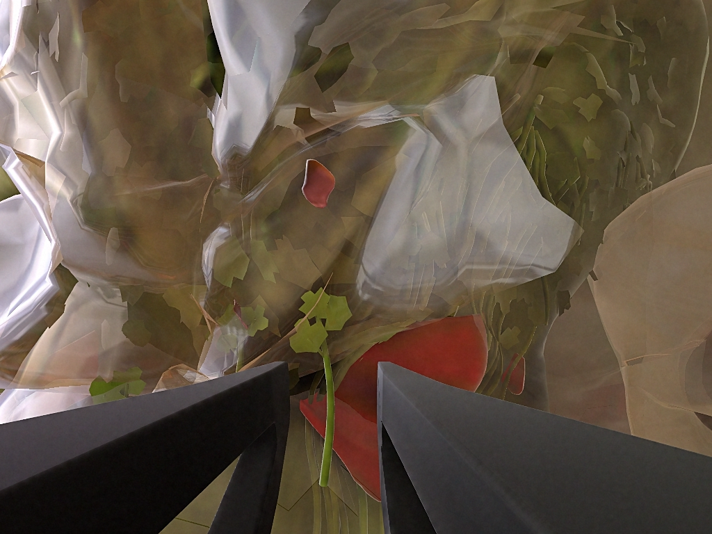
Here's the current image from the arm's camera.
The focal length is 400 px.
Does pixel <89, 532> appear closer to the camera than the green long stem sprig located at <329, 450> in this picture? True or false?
True.

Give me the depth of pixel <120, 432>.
~1.2in.

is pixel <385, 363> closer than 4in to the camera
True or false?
True.

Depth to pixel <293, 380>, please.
~4.3in.

